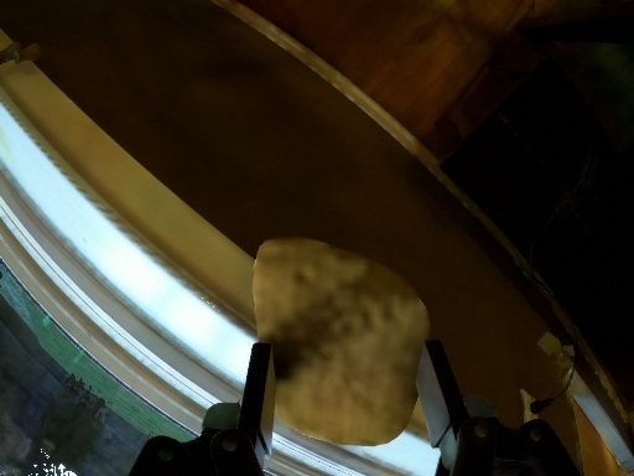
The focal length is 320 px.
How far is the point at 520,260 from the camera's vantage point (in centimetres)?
111.2

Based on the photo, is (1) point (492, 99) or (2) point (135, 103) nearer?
(2) point (135, 103)

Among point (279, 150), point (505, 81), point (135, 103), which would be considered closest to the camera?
point (135, 103)

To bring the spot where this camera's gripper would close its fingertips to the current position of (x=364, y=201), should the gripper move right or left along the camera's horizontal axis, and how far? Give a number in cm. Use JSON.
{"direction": "right", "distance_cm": 6.9}

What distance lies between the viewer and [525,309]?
82.1 centimetres

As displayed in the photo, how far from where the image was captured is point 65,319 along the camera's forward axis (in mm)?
246

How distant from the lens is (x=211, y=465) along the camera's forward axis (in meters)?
0.071

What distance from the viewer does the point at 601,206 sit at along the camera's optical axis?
21.43 inches

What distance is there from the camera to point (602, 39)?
36.3 centimetres

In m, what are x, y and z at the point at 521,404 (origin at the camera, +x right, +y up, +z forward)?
(0.393, -0.319, 0.469)

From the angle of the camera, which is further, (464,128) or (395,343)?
(464,128)

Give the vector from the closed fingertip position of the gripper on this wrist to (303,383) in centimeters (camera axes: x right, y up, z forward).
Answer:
(-1.7, -1.2, -0.6)

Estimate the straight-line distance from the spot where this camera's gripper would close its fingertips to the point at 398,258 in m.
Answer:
0.385

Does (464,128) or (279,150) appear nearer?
(279,150)

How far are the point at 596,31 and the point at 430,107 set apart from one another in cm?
62.7

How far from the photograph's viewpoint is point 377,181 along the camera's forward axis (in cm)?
63.1

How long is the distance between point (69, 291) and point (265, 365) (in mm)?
262

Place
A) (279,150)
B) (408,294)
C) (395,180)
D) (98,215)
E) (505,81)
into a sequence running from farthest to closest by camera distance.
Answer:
(505,81) → (395,180) → (279,150) → (98,215) → (408,294)

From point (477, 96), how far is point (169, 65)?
91.7 cm

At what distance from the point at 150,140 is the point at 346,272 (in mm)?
311

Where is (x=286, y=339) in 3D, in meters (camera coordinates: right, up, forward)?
(-0.011, -0.036, 0.111)

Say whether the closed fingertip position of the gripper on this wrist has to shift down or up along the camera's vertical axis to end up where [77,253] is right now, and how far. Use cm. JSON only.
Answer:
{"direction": "up", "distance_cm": 3.1}

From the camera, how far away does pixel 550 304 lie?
1115 mm

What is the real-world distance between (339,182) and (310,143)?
0.313 ft

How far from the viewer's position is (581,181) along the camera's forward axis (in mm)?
531

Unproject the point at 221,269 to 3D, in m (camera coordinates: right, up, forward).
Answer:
(-0.078, -0.026, 0.251)

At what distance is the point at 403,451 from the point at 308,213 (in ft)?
0.996
